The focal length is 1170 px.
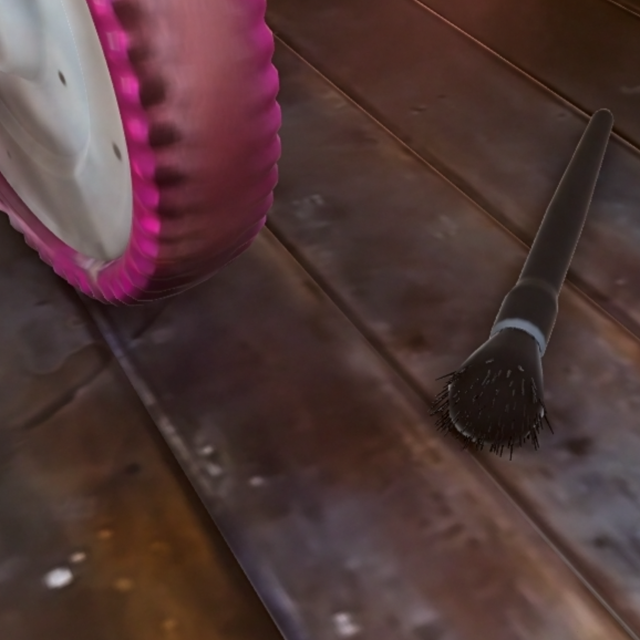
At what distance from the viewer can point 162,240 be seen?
35.3cm

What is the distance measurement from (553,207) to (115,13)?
0.19m

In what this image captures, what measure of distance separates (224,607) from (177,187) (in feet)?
0.39

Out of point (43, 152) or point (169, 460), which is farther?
point (43, 152)

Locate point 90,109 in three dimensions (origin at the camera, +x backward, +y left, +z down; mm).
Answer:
(-361, 69, -63)

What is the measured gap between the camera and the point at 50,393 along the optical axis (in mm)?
410

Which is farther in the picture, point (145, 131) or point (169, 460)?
point (169, 460)

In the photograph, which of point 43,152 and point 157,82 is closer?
point 157,82

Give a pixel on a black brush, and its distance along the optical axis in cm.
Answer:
(503, 381), 34.8 cm

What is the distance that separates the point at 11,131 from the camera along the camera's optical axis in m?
0.44

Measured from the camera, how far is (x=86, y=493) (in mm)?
368

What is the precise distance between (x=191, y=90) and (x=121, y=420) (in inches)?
4.94

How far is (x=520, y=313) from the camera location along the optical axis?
379 mm

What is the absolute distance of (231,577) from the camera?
1.095 feet

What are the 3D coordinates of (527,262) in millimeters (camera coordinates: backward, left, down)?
(-409, -73, -20)

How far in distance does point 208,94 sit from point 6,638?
6.29 inches

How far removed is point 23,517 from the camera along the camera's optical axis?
1.190ft

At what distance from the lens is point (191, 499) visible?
36.1cm
